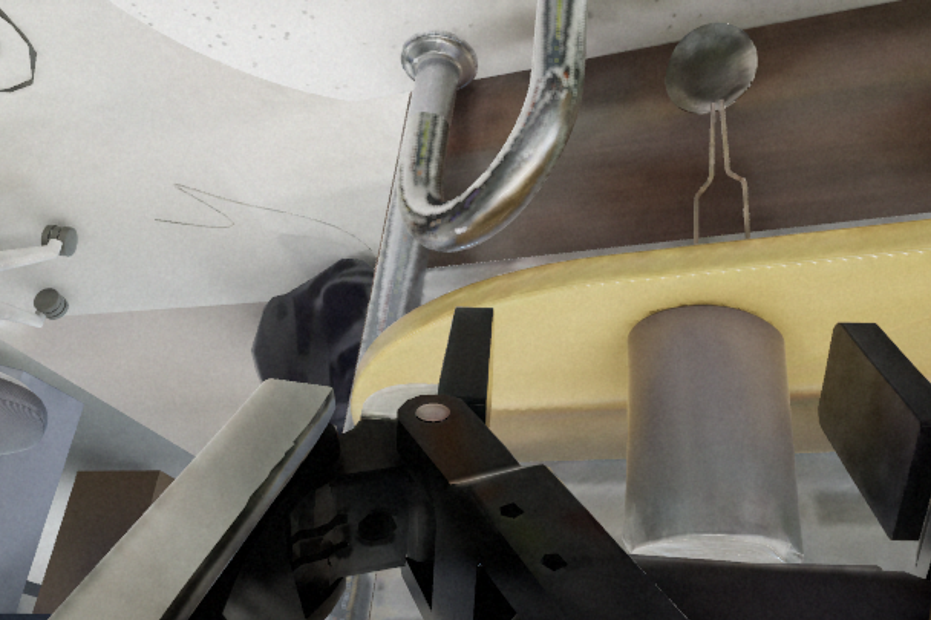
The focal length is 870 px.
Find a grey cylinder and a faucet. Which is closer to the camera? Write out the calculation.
Grey cylinder: at (715, 401), depth: about 21.5 cm
Faucet: at (541, 132), depth: about 28.7 cm
Comparison: 21.5 < 28.7
Closer to the camera: grey cylinder
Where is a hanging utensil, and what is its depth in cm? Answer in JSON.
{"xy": [720, 58], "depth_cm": 38.0}
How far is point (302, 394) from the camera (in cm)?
11.3
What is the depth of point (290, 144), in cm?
148.3
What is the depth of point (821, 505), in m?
0.312
